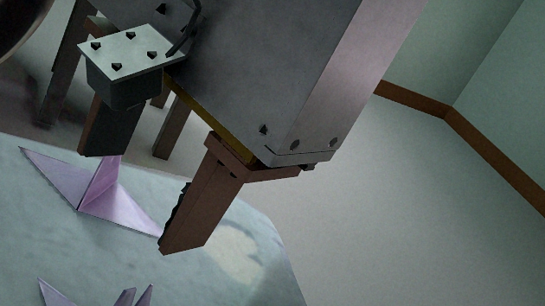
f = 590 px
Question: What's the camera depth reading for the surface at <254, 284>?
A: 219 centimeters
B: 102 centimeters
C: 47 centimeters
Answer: C

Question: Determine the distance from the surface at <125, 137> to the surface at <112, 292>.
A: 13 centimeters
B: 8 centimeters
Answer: A

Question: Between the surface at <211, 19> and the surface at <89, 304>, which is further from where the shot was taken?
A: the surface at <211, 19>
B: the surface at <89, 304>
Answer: B

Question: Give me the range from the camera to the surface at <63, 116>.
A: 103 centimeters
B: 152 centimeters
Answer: B

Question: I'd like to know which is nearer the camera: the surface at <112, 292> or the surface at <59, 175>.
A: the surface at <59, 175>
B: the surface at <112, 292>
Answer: B

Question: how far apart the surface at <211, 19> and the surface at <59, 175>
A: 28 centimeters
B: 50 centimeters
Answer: A

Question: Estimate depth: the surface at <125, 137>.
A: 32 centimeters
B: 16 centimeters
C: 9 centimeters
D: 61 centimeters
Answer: A

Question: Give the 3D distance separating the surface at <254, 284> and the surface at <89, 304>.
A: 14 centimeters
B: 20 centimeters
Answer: A

